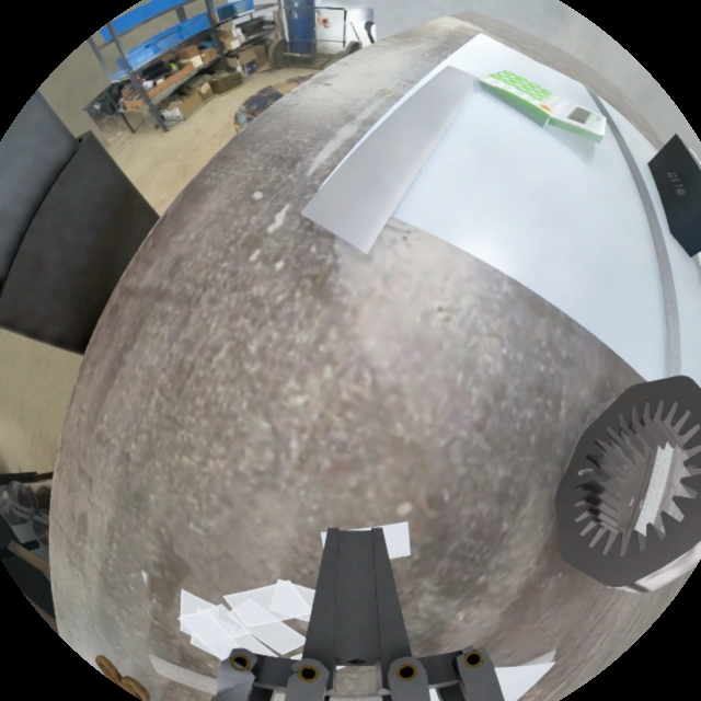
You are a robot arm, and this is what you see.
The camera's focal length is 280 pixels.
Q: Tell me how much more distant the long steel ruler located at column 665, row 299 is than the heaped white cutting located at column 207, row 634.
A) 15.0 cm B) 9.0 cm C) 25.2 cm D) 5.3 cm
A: D)
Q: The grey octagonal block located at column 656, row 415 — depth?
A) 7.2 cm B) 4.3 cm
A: A)
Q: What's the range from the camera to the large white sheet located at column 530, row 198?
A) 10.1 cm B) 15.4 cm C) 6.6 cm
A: B)
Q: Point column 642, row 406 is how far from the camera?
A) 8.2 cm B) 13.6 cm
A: A)
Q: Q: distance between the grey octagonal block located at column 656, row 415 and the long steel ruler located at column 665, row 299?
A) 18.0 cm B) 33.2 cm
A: A)
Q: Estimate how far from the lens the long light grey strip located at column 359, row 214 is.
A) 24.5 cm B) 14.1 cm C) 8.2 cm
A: B)
